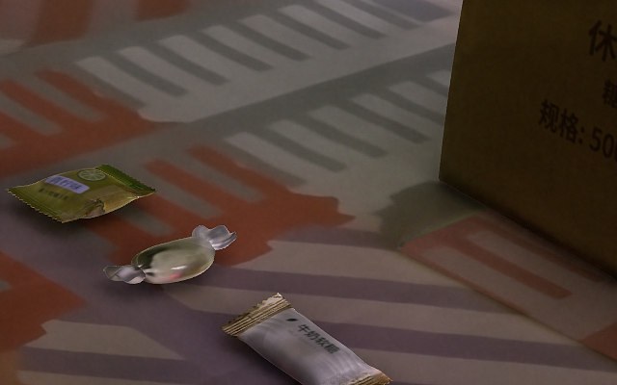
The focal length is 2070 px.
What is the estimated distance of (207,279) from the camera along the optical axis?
2.351 ft

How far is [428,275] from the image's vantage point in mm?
737

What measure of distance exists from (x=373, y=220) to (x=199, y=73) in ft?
0.481

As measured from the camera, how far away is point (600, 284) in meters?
0.745

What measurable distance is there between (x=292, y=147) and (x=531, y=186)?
0.352ft

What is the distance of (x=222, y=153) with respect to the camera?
2.667ft

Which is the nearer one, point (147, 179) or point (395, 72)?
point (147, 179)

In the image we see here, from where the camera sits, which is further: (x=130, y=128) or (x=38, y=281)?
(x=130, y=128)

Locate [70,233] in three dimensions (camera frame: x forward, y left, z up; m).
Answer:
(0.737, 0.085, -0.015)

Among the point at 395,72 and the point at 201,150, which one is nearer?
the point at 201,150

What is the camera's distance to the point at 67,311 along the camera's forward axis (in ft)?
2.251

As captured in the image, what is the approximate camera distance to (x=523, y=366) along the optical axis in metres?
0.685

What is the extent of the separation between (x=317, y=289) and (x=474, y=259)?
0.220 feet

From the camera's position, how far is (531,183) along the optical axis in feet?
2.517

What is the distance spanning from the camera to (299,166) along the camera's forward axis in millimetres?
810

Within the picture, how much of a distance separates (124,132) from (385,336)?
0.177 metres

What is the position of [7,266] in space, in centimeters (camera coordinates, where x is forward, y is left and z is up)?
(71.0, 10.3, -2.5)
